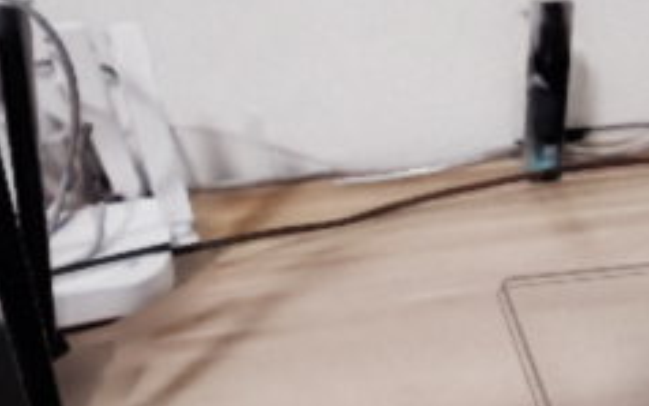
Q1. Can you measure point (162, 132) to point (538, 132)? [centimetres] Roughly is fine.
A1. 30 centimeters

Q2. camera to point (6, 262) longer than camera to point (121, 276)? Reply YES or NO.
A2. NO

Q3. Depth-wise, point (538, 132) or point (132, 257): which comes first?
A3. point (132, 257)

